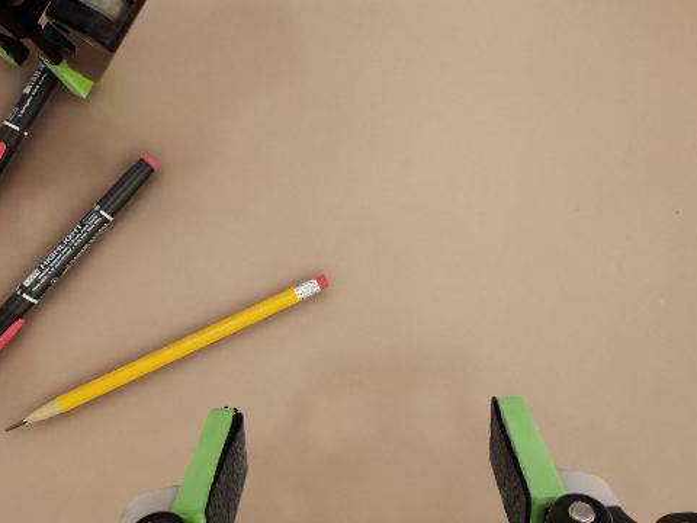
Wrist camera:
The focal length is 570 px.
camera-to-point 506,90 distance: 12.4 inches
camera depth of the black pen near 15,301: 10.5 inches
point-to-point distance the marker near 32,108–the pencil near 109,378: 5.3 inches
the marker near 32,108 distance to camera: 11.0 inches
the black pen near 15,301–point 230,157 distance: 4.7 inches
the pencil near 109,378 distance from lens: 10.6 inches
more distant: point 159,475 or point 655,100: Point 655,100
